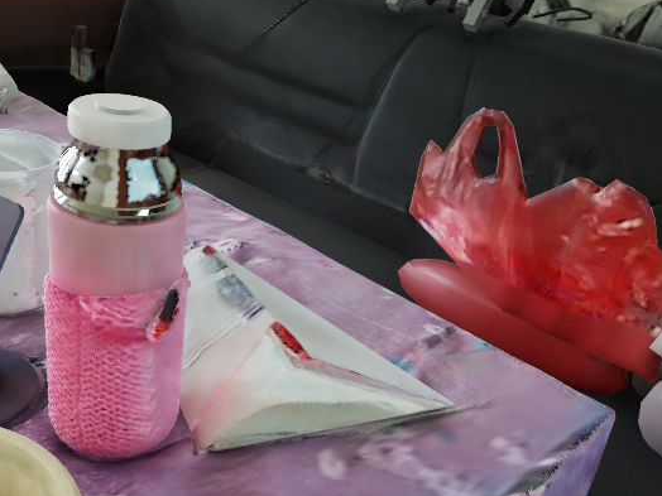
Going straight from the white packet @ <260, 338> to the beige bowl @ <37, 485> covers 17 cm.
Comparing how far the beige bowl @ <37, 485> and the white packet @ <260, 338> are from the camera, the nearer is the beige bowl.
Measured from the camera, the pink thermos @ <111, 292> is 37 cm away.
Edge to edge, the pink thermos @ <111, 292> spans 7 cm.
